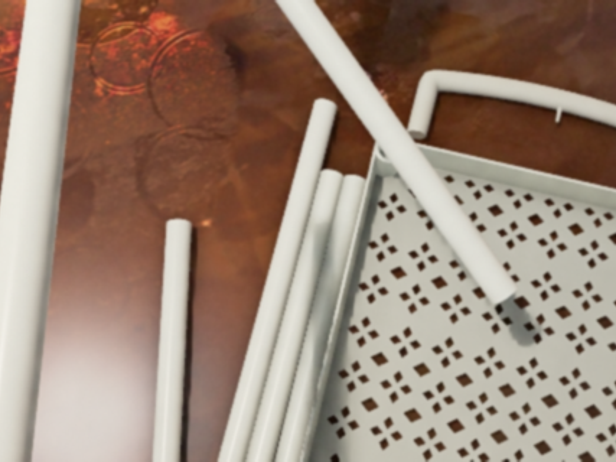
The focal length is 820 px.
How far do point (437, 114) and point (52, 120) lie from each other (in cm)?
36.8

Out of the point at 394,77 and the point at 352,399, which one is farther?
the point at 394,77

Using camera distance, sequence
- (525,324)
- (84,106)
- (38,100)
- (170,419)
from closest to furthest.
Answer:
(38,100) → (170,419) → (525,324) → (84,106)

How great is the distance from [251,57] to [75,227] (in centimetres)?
16.7

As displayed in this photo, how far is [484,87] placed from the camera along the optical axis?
553 millimetres

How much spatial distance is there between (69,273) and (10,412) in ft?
1.071

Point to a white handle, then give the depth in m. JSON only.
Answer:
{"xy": [603, 114], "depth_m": 0.549}

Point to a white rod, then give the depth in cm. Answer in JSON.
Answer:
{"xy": [243, 404], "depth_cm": 48.3}

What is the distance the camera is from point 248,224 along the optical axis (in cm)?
53.4

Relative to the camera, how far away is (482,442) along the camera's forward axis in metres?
0.487

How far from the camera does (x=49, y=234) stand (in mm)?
225

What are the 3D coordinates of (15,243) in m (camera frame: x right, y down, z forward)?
(-0.078, 0.003, 0.218)

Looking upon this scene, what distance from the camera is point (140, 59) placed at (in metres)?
0.569

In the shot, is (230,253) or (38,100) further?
(230,253)

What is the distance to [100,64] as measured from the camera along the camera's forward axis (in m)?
0.567

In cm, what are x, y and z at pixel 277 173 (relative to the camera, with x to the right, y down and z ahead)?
(-2.0, -3.8, 54.5)

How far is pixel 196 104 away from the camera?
1.834 feet

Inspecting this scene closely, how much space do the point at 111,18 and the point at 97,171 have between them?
0.116 metres

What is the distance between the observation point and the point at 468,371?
1.638ft
